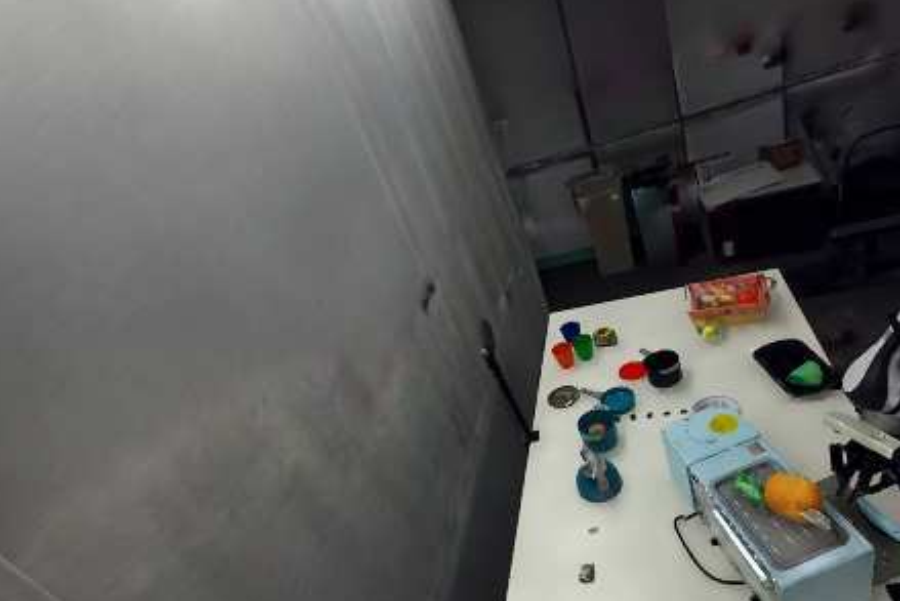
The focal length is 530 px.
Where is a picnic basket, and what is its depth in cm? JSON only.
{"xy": [734, 284], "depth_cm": 188.5}
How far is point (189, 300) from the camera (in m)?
0.908
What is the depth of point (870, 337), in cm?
262.5
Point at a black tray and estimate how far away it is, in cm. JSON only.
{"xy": [798, 351], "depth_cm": 162.2}
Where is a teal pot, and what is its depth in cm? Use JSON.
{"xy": [609, 437], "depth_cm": 151.6}
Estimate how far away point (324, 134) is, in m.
1.402
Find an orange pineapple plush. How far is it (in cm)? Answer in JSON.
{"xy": [802, 509], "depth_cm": 94.4}
